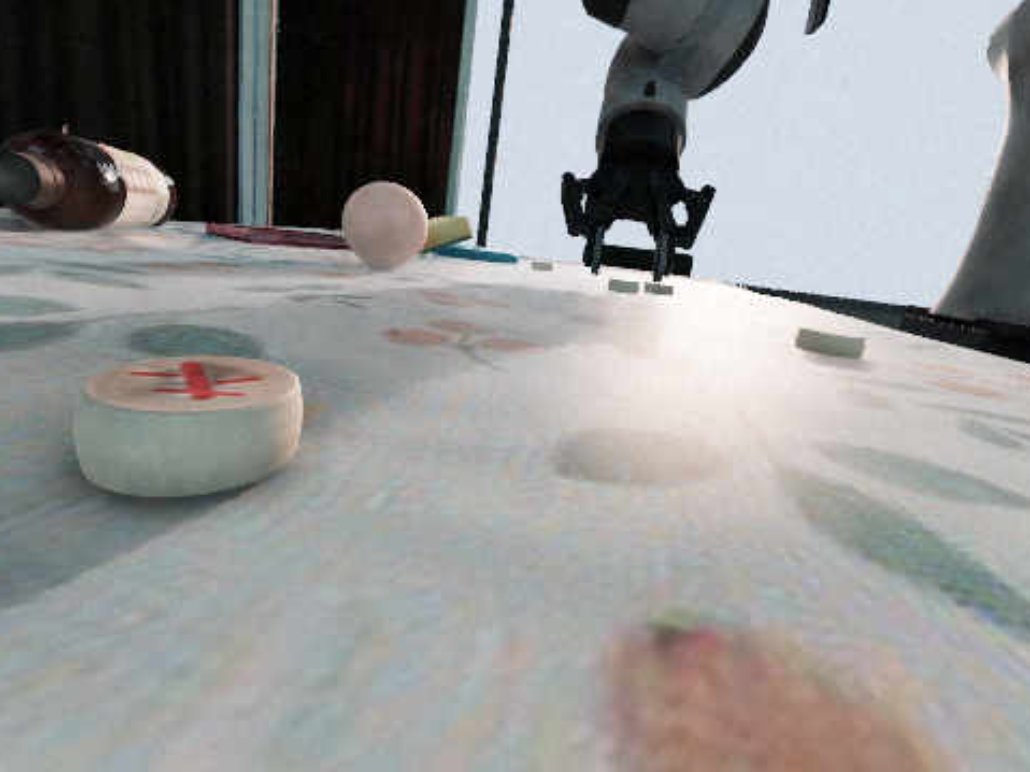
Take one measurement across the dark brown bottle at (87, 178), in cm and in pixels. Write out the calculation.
Actual span: about 5.8 cm
Edges: (85, 140), (91, 231)
Span in pixels = sqrt((91 - 85)^2 + (231 - 140)^2) = 91 px
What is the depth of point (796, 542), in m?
0.06
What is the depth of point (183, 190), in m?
0.66
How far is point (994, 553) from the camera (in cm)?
6.5
